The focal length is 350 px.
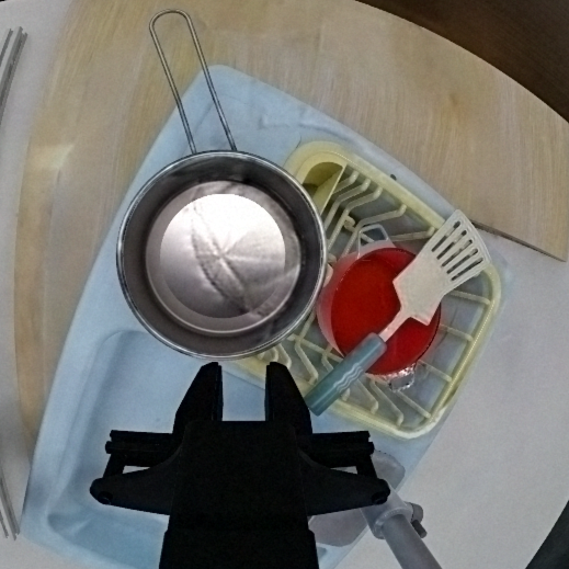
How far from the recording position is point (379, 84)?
0.289 metres

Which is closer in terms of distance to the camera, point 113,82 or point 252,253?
point 252,253

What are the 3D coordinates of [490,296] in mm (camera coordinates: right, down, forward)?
(154, 4, 227)

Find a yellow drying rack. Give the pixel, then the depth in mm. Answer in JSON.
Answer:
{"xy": [322, 177], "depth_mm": 218}

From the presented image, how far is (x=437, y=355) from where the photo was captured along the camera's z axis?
0.247 m

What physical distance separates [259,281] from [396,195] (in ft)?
0.324

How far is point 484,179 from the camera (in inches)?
12.66

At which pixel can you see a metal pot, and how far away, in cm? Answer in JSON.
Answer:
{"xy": [188, 241], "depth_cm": 18.0}

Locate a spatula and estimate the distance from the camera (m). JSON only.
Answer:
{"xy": [418, 300], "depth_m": 0.207}

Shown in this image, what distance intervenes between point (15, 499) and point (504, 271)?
54.5cm

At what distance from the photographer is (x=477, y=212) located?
12.68 inches

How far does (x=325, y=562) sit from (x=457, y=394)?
0.182 metres

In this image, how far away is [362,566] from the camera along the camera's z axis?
1.174ft

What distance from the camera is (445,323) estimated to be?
0.257m

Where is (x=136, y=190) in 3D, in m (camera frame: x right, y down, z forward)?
(-0.081, -0.055, 0.177)

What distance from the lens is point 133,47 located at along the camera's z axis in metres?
0.240

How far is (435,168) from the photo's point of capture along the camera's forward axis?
0.308 metres

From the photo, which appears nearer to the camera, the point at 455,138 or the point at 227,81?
the point at 227,81

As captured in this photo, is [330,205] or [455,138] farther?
[455,138]

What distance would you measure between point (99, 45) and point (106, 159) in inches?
4.78
